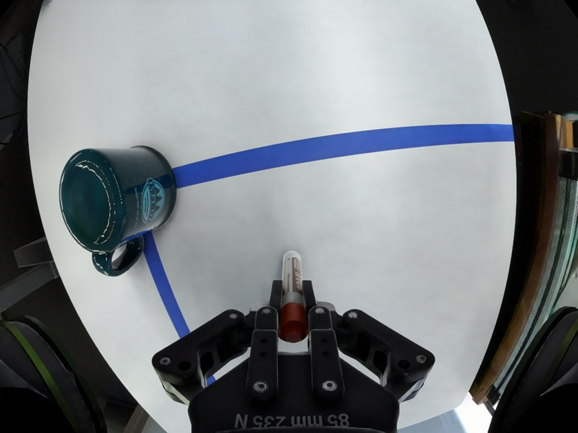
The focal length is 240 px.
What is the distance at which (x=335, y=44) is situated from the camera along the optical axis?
0.680 feet

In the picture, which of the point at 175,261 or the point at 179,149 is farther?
the point at 175,261

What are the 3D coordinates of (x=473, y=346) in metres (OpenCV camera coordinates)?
(0.335, 0.236, 0.302)

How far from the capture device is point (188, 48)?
209 millimetres

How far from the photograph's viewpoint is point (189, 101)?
8.85 inches

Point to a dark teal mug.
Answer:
[102,185]

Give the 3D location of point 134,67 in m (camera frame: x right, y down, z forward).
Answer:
(-0.190, -0.183, 0.213)

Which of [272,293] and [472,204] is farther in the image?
[472,204]

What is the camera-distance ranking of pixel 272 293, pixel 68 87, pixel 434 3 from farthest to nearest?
pixel 68 87, pixel 434 3, pixel 272 293

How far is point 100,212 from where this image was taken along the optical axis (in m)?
0.163

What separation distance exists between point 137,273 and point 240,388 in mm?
272

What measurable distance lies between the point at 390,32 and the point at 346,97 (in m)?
0.103

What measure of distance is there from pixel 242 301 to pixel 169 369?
0.203m

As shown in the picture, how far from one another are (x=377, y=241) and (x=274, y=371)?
207 millimetres

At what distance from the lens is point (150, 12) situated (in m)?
0.193

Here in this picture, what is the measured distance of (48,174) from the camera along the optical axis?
0.804 feet

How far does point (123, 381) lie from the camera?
1.138 feet

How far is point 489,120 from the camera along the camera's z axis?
0.711 feet
